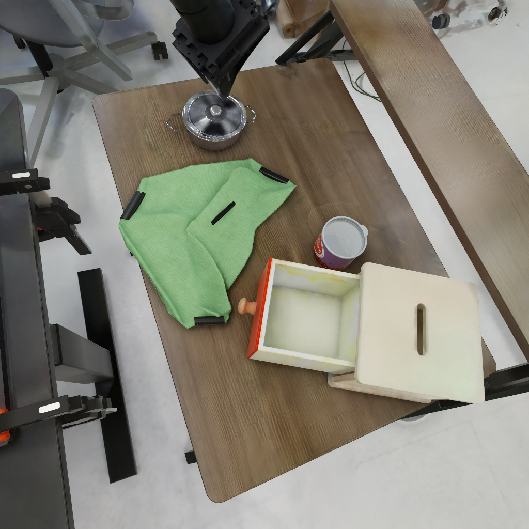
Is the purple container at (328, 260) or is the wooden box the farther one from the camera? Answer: purple container
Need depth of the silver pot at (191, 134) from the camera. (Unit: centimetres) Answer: 58.8
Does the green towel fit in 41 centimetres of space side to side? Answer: yes
